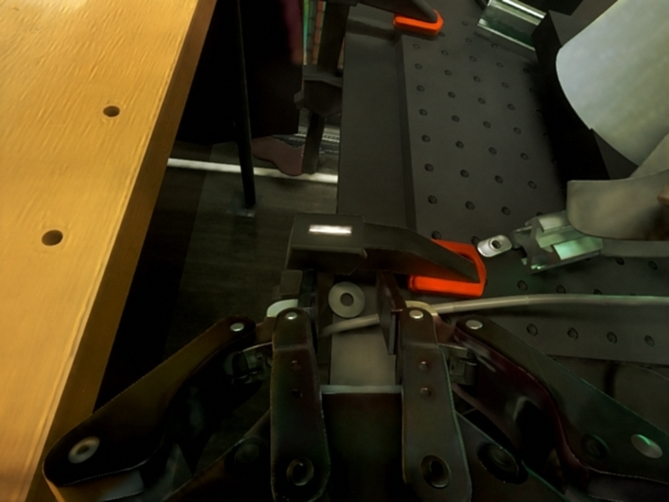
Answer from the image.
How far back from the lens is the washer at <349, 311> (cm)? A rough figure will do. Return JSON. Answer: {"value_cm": 17}
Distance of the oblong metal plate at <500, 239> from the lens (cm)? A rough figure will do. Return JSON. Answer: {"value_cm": 19}
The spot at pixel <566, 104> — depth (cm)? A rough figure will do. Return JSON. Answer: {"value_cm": 21}
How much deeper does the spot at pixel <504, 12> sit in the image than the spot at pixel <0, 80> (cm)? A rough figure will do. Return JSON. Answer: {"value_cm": 9}
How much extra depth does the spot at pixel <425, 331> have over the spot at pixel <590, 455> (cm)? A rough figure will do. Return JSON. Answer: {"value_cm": 4}
